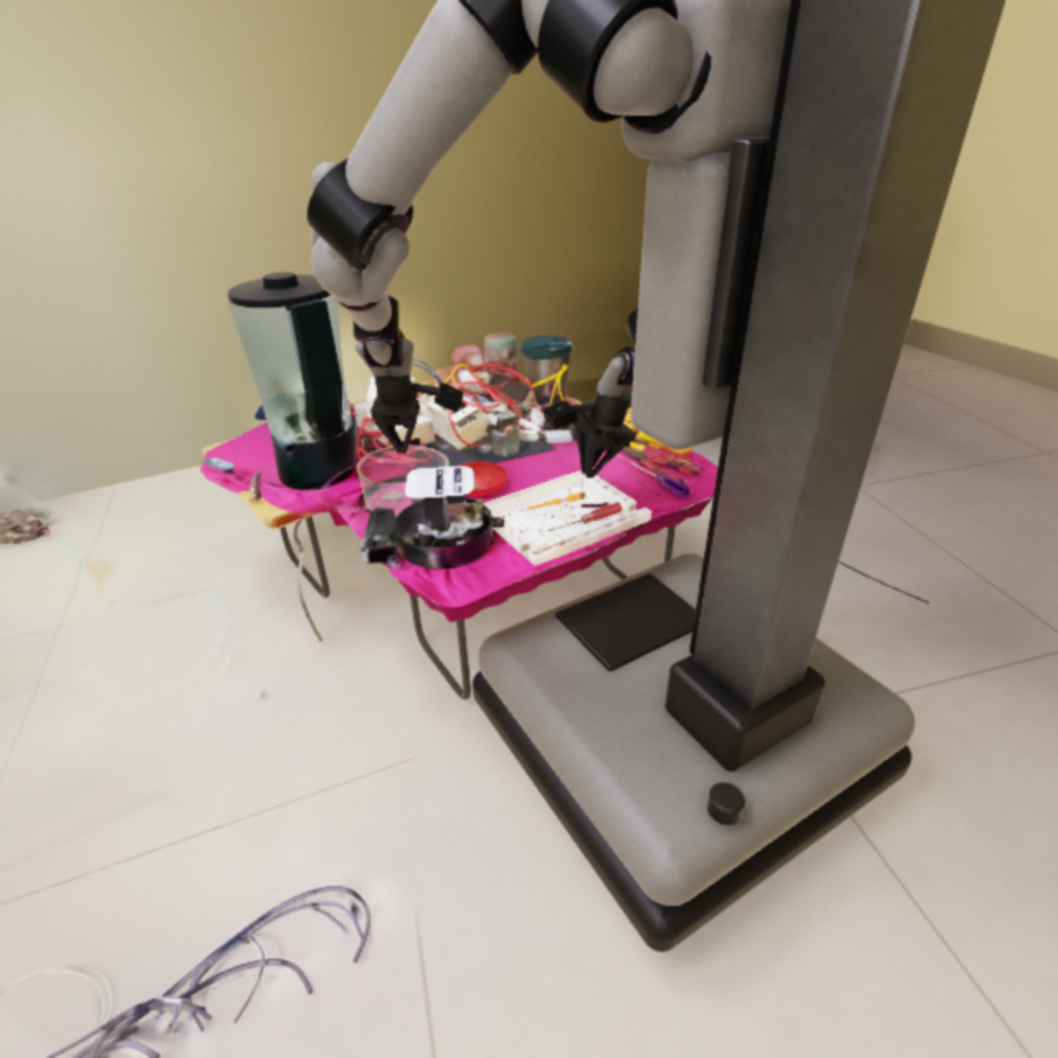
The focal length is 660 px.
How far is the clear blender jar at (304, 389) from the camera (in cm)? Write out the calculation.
Physical span ≈ 15.5 cm
Endpoints: (259, 397), (345, 383)
Apparent span = √((345 - 259)² + (397 - 383)²) = 87 px
Distance = focal length × physical span / apparent span = 660 × 15.5 / 87 = 117.6 cm
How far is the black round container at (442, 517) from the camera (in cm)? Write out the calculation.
Physical span ≈ 20.3 cm
Endpoints: (369, 517), (492, 517)
Apparent span = 492 - 369 = 123 px
Distance = focal length × physical span / apparent span = 660 × 20.3 / 123 = 108.9 cm
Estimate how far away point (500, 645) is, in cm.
101.9
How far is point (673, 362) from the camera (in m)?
0.669
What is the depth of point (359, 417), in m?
1.405
